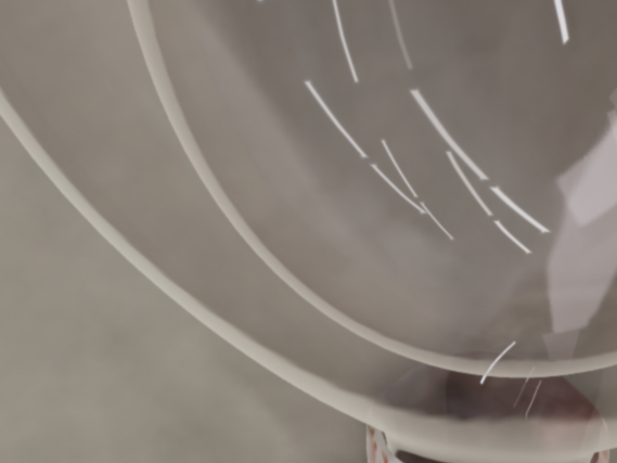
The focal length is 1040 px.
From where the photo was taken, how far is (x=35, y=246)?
102 millimetres

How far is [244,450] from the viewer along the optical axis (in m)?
0.116

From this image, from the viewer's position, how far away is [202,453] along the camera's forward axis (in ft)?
0.378

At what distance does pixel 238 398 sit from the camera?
11.3cm

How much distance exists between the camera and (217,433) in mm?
114

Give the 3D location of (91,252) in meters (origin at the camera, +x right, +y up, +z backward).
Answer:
(-0.021, -0.002, -0.103)

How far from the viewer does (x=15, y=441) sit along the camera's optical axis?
111 millimetres

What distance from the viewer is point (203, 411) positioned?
0.370 feet

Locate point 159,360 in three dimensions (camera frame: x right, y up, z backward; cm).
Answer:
(-1.6, -1.4, -10.9)

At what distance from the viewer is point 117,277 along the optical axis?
0.105 m

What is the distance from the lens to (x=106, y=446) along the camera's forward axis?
0.113 m
